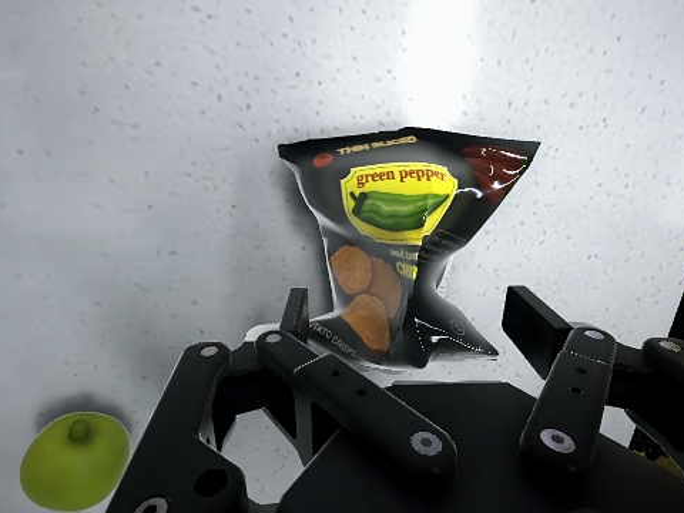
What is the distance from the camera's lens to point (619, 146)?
0.225 meters

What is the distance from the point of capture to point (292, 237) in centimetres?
22.7

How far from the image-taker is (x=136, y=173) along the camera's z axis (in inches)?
8.17

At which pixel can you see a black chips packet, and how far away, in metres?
(401, 317), 0.166 metres

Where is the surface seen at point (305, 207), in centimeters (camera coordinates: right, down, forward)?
(-2.2, -3.0, 22.2)

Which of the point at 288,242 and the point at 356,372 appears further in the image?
the point at 288,242

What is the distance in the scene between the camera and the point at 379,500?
66mm

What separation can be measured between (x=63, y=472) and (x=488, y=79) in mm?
333

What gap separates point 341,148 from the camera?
185mm

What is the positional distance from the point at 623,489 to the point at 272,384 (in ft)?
0.278

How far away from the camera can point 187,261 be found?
227 mm

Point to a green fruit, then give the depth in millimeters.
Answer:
[77, 463], 215 millimeters

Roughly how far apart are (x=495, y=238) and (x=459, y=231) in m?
0.068

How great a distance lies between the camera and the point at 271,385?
11.1 cm

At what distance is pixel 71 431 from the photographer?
0.221 m

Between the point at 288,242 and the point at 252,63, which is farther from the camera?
the point at 288,242

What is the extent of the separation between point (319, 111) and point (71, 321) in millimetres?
205

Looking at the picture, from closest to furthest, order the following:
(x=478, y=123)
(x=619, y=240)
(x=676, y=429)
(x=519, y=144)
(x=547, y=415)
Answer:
(x=547, y=415), (x=676, y=429), (x=519, y=144), (x=478, y=123), (x=619, y=240)

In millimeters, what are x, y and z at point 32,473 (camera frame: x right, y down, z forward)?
(-180, 126, 211)
